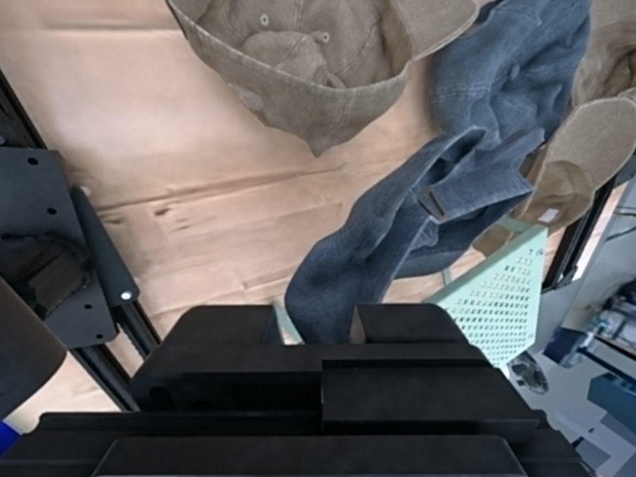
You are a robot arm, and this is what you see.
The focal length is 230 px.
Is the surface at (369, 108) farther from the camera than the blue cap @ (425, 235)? yes
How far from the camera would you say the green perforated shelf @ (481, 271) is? 22.9 cm
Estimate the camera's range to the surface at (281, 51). 19.5 cm
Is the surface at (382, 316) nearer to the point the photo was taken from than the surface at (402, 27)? yes
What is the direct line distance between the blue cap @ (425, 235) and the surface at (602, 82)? 55.5 cm
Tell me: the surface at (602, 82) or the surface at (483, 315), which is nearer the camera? the surface at (483, 315)
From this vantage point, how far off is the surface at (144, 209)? 23.9 cm
